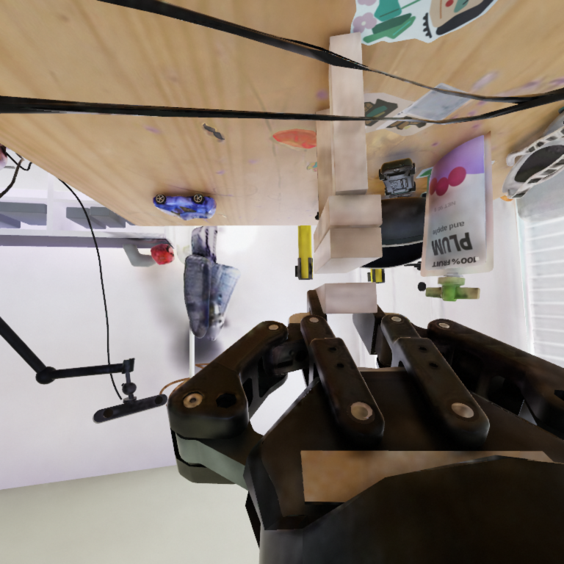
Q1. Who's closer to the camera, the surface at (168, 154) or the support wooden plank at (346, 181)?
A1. support wooden plank at (346, 181)

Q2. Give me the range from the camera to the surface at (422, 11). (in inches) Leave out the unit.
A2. 4.8

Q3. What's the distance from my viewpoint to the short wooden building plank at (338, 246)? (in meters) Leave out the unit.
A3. 0.133

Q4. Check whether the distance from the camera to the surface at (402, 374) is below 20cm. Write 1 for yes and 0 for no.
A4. 1

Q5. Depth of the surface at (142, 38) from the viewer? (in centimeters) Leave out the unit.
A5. 13.1

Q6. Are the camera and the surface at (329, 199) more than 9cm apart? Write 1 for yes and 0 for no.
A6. 1

